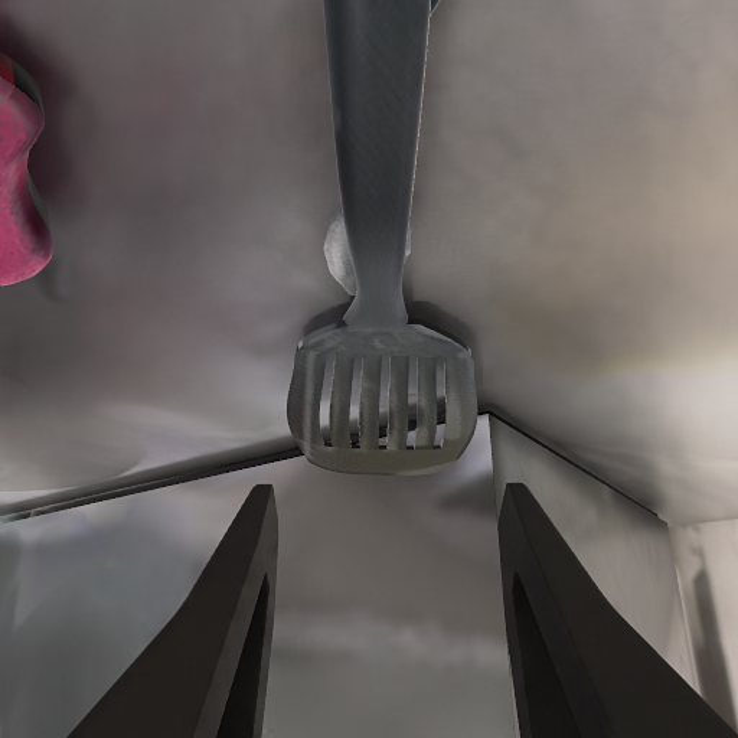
The dark grey slotted spatula seen at x=365, y=113 appears at a camera distance of 15 cm.
Straight-line distance, the dark grey slotted spatula seen at x=365, y=113 to the surface at x=314, y=95: 3 cm.
The camera depth at the surface at x=476, y=495 is 35 cm.
